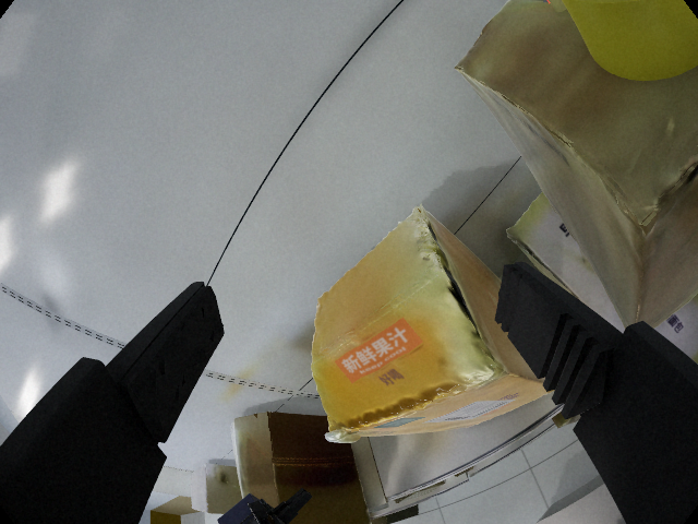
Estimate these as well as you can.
Which is closer: point (x=331, y=511), the yellow cardboard box @ (x=408, y=295)?
Answer: the yellow cardboard box @ (x=408, y=295)
Can you tell how far point (x=442, y=389) is from the camera?
Answer: 21.6 centimeters
In this picture, how far from the camera is point (x=627, y=106)?
Answer: 8.4 centimeters
Taking 10 centimeters as the threshold, is point (x=469, y=288) beyond it from the camera? Reply YES or NO.
Answer: YES
what is distance between point (x=219, y=484) and the yellow cardboard box @ (x=408, y=295)
Answer: 109.4 centimeters
